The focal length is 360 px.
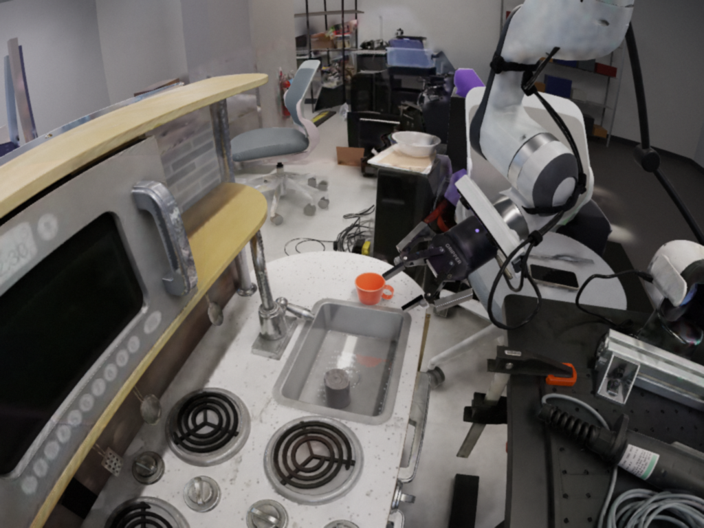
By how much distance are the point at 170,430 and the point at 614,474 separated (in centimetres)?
55.8

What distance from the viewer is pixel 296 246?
1.908 m

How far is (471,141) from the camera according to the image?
504 millimetres

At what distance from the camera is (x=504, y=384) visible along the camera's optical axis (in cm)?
37.6

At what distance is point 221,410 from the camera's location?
1.609ft

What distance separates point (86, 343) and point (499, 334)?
3.965 ft

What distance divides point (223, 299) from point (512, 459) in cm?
57.9

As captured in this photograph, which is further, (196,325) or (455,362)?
(455,362)

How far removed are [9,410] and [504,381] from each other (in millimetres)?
456

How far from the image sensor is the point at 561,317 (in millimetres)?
449

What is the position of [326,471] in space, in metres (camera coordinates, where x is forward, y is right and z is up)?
(0.406, -0.032, -0.262)

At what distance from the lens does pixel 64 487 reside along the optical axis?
170 millimetres

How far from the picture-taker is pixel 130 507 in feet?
1.107

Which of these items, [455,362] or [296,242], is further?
[296,242]

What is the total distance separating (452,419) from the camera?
1062mm

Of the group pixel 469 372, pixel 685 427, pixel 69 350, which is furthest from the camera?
pixel 469 372

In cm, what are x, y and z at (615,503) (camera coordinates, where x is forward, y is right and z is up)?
(21.4, 23.5, -21.4)
